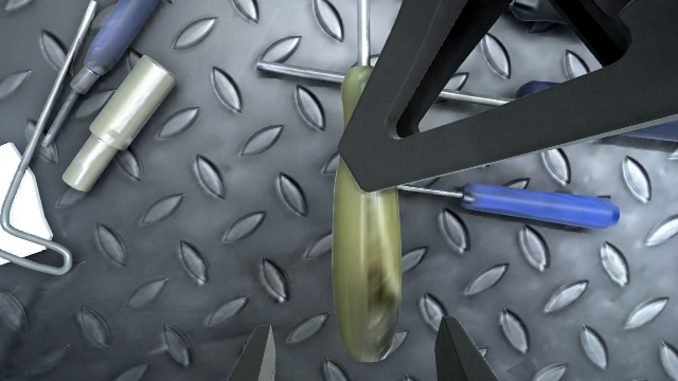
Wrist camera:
(1) how far left or right do the fingers have to go to be in line with the blue screwdriver at 119,30
Round it.
Solution: 11 cm to the left.
(2) which one closer to gripper, the pale stepped cylinder at 137,112 or the white paper sheet at 19,216?
Solution: The pale stepped cylinder.
(3) how far is the spot at 618,153 off the gripper centerline, left or right? Round it.
Solution: 15 cm to the right.
(4) Compared with the jaws, is the spot at 442,39 on the left or the right?
Solution: Right.
(5) The gripper must shift which way to line up with the spot at 268,22, left or right?
Solution: Left.
(6) What is the forward (approach-axis) distance from the jaw tips to the blue screwdriver at 119,30? Round it.
Solution: 17 cm.
